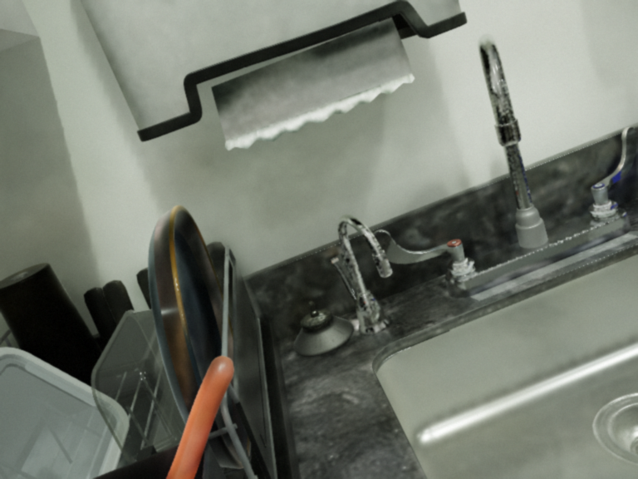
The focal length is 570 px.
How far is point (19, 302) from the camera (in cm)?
62.5
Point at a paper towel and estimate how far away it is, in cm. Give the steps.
Location: (348, 86)
Edges: (221, 122), (405, 51)
Apparent size = sqrt((405 - 221)^2 + (122 - 51)^2) = 197 px
Real size: about 20.0 cm
Distance from the camera = focal length * real size / apparent size = 570 * 20.0 / 197 = 57.9 cm
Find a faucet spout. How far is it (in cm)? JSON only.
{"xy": [501, 106], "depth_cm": 55.8}
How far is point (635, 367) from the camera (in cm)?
71.1
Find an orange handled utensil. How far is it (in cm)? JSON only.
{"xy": [191, 457], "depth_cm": 33.5}
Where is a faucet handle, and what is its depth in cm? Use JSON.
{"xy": [387, 245], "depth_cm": 73.4}
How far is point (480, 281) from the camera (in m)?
0.721
